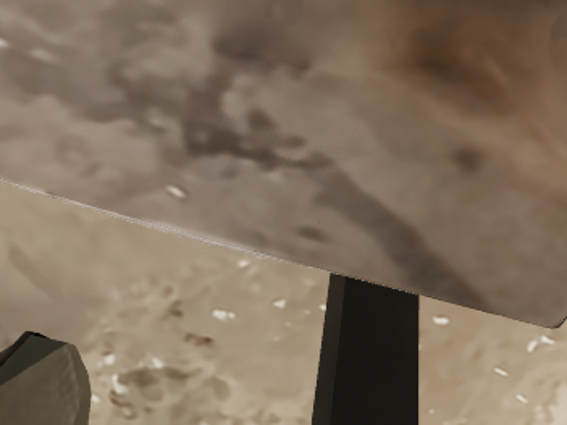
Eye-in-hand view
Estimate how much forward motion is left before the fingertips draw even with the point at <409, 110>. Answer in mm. About 152 millimeters
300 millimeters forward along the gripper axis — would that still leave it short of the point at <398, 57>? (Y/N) N
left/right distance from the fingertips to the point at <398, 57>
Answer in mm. 3 millimeters to the left
